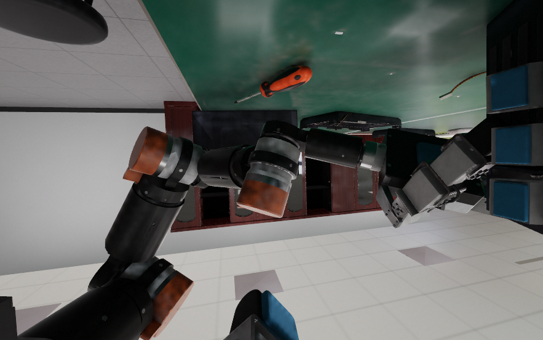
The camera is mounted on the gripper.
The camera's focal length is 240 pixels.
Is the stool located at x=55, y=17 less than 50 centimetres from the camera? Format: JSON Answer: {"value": false}
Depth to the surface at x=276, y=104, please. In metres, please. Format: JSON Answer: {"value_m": 0.57}
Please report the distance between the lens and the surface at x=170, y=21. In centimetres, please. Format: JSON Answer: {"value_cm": 21}
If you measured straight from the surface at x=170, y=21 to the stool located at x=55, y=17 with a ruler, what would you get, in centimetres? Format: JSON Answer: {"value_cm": 80}
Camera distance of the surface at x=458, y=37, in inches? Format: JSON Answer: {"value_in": 9}
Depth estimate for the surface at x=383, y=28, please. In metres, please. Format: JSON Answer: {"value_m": 0.22}
